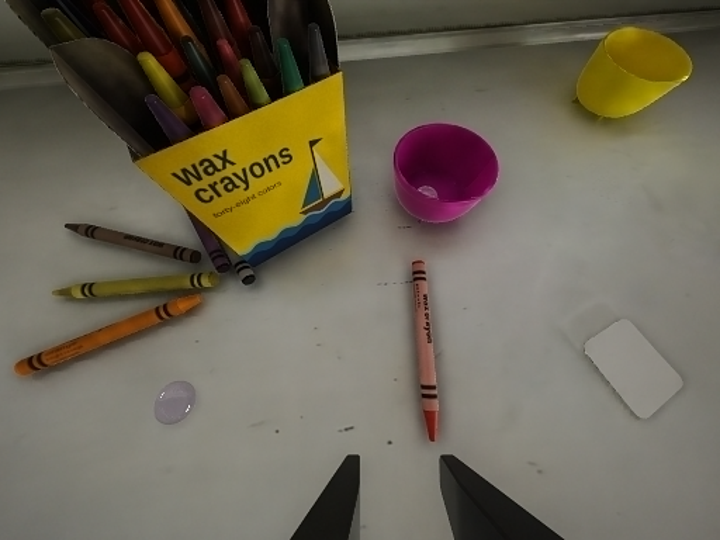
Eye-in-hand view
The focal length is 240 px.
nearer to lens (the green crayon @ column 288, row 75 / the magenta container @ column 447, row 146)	green crayon
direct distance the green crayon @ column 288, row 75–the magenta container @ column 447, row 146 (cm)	11
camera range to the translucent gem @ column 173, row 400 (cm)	12
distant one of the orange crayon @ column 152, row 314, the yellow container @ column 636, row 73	yellow container
